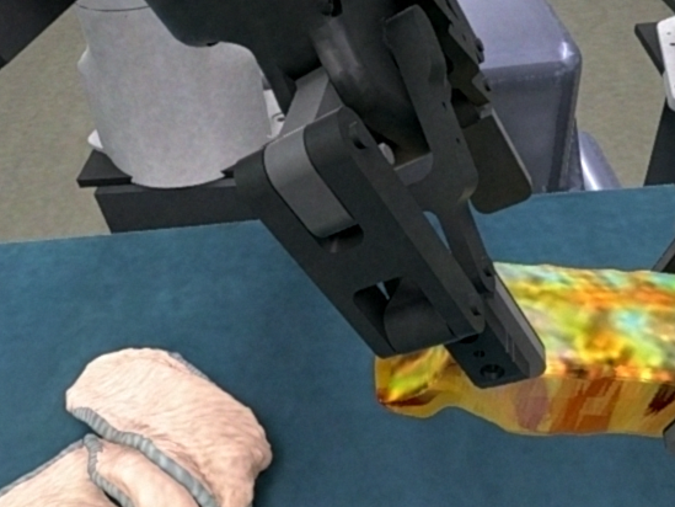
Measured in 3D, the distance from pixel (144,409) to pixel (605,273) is 24.2 centimeters.
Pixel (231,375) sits 39.6 centimeters from the camera.
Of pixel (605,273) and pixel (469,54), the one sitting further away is pixel (605,273).
